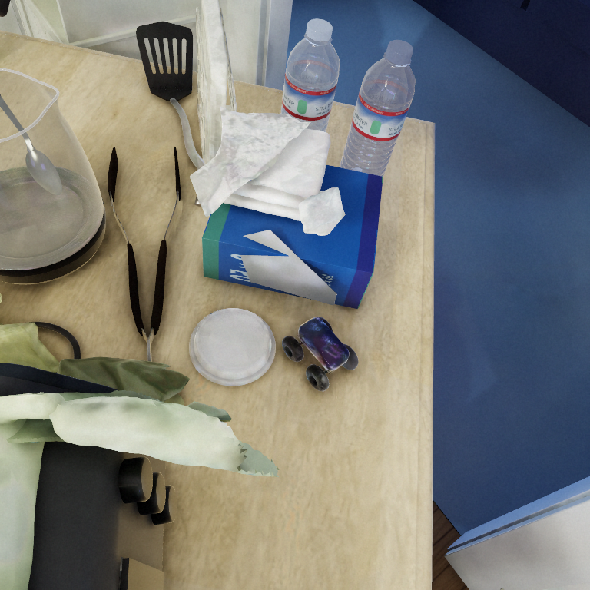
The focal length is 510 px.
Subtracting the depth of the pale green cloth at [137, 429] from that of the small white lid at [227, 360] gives 24 centimetres.
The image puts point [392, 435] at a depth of 52 centimetres.
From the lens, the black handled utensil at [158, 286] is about 56 centimetres away.
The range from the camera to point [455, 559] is 126 centimetres.
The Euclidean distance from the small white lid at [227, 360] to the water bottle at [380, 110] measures 34 centimetres.
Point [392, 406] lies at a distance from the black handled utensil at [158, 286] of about 28 centimetres.
